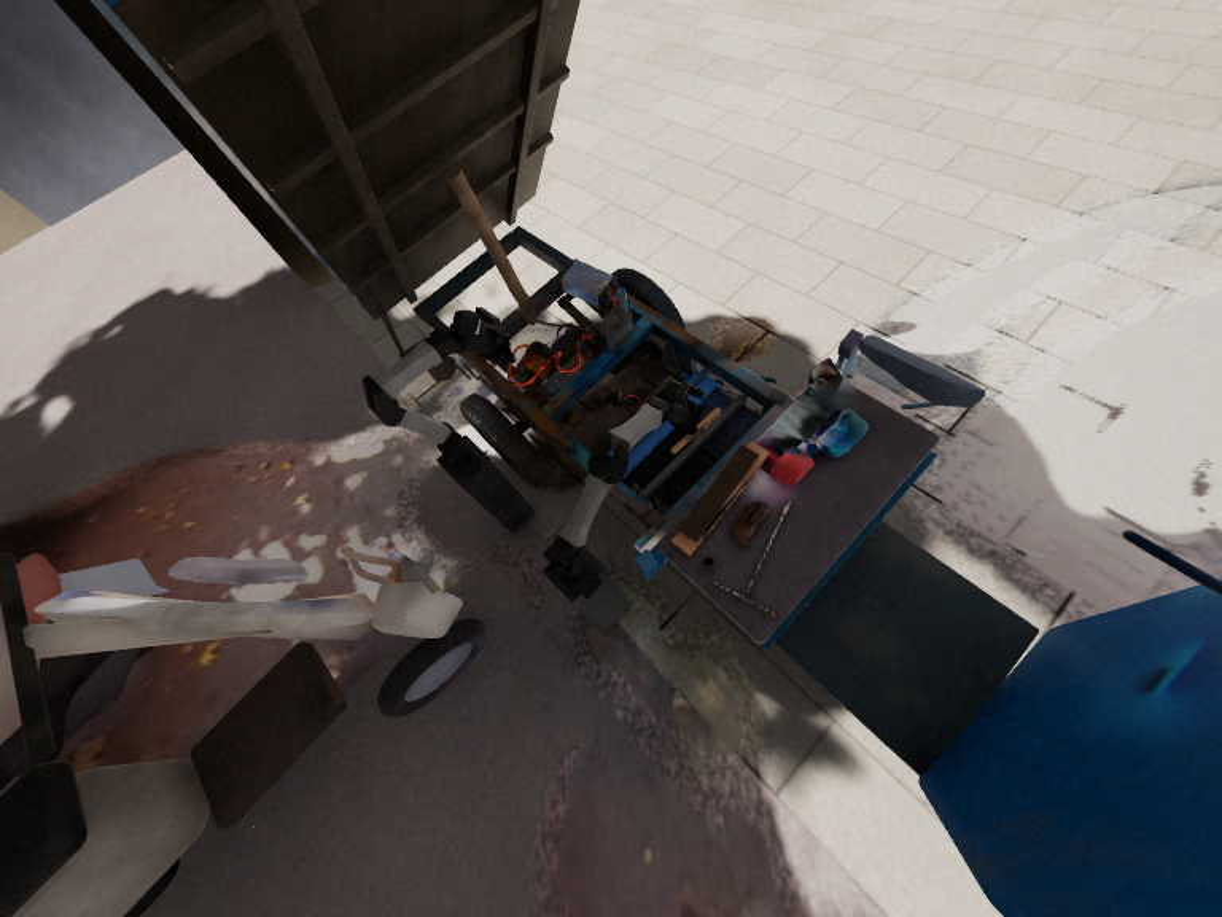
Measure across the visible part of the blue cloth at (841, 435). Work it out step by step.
True span ~ 13.8 cm
Edge pixels: (825, 453), (859, 417)
Span in pixels = sqrt((859 - 825)**2 + (453 - 417)**2) = 50 px
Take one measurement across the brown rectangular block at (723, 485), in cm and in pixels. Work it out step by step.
True span ~ 30.2 cm
Edge pixels: (687, 536), (750, 448)
Span in pixels = sqrt((750 - 687)**2 + (536 - 448)**2) = 108 px
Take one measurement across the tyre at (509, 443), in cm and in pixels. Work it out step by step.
True span ~ 47.2 cm
Edge pixels: (466, 397), (545, 481)
Span in pixels = sqrt((545 - 466)**2 + (481 - 397)**2) = 115 px
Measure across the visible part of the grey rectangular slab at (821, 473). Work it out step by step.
True span ~ 72.6 cm
Edge pixels: (708, 595), (886, 404)
Span in pixels = sqrt((886 - 708)**2 + (595 - 404)**2) = 261 px
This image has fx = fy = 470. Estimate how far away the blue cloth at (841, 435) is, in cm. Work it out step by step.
Depth = focal length * true span / span in pixels = 470 * 13.8 / 50 = 129.7 cm
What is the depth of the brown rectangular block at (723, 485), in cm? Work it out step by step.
Depth = focal length * true span / span in pixels = 470 * 30.2 / 108 = 131.4 cm
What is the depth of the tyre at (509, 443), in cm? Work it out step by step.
Depth = focal length * true span / span in pixels = 470 * 47.2 / 115 = 192.9 cm
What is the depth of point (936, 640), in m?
1.409
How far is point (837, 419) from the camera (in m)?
1.288
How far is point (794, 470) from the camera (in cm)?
121.2
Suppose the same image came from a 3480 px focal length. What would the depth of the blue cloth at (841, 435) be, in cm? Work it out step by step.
Depth = focal length * true span / span in pixels = 3480 * 13.8 / 50 = 960.5 cm
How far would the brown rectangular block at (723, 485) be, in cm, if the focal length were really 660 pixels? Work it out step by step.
Depth = focal length * true span / span in pixels = 660 * 30.2 / 108 = 184.6 cm
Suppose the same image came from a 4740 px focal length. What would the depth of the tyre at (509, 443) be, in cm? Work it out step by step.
Depth = focal length * true span / span in pixels = 4740 * 47.2 / 115 = 1945.5 cm
